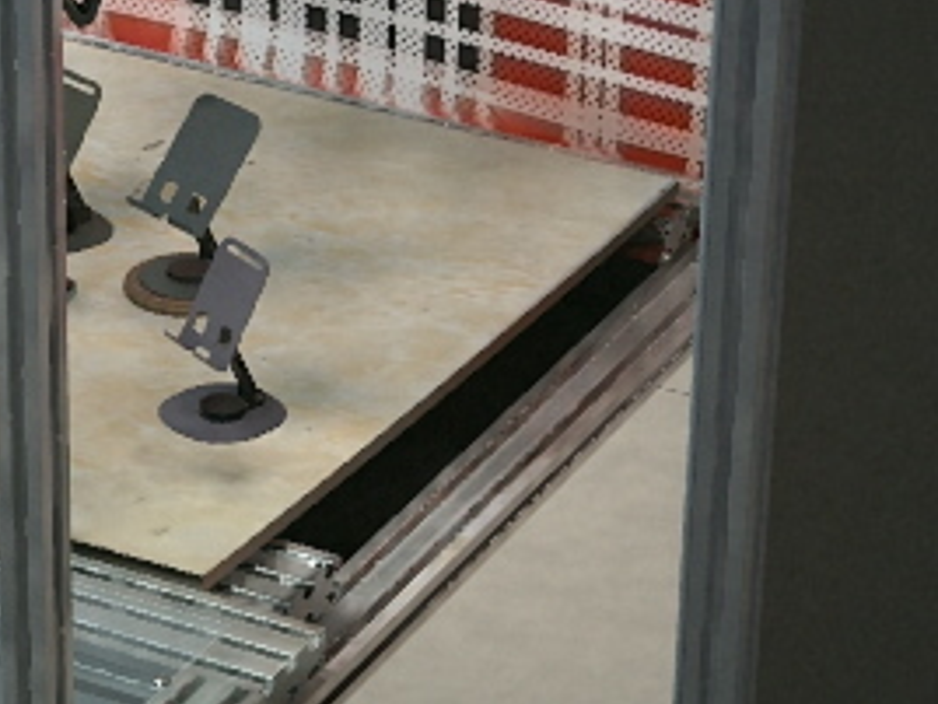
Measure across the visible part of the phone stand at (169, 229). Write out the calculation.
True span ≈ 16.0 cm
Edges: (141, 307), (217, 98)
Span in pixels = sqrt((217 - 141)^2 + (307 - 98)^2) = 222 px
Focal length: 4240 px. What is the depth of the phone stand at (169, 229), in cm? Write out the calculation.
Depth = focal length * true span / span in pixels = 4240 * 16.0 / 222 = 305.6 cm
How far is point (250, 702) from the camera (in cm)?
260.3
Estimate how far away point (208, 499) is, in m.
2.803
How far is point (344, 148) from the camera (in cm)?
330.2
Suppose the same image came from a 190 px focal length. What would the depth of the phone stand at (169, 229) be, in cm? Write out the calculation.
Depth = focal length * true span / span in pixels = 190 * 16.0 / 222 = 13.7 cm
